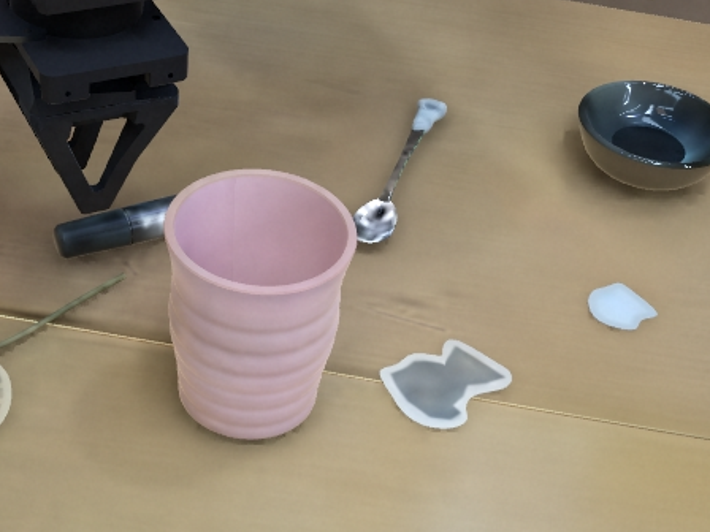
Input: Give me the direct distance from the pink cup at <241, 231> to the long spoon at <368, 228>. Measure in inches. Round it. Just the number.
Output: 5
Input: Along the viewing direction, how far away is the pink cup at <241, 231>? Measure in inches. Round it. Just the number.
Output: 23
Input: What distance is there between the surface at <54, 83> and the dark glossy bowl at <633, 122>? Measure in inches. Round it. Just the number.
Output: 15
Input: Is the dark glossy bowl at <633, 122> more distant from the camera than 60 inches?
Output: no
